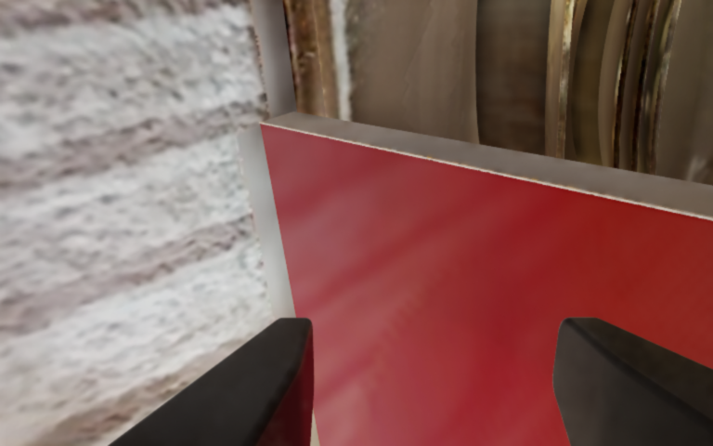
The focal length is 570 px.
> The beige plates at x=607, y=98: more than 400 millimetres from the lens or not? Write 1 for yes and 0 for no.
0
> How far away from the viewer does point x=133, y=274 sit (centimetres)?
26 centimetres
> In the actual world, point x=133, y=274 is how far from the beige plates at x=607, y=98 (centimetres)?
23 centimetres
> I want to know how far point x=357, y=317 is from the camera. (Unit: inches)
9 inches
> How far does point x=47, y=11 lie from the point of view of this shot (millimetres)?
211 millimetres
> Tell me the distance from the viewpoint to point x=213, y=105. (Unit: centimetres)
27 centimetres
